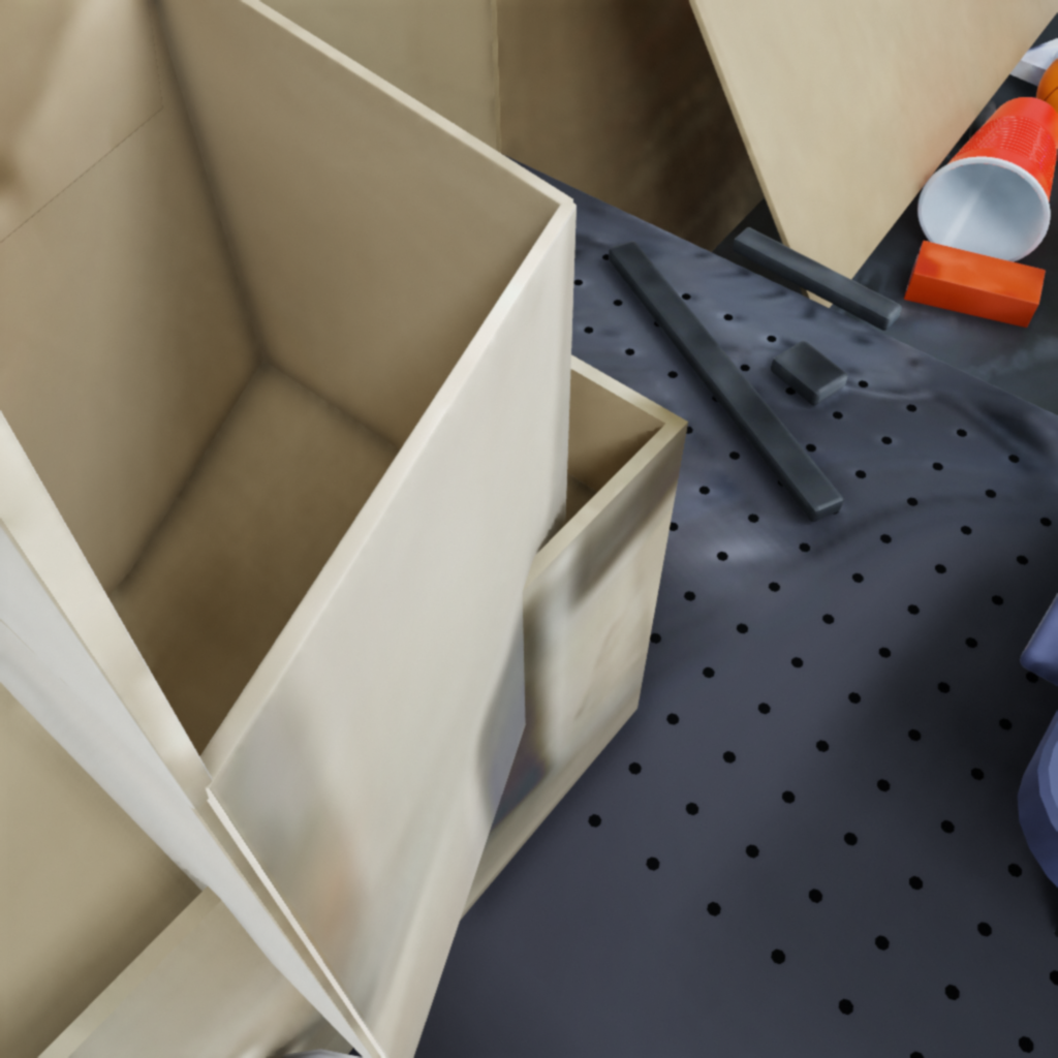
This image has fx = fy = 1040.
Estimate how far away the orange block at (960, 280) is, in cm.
59.5
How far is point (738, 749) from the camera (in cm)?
38.6
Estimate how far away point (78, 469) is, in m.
0.252
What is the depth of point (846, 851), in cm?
36.3
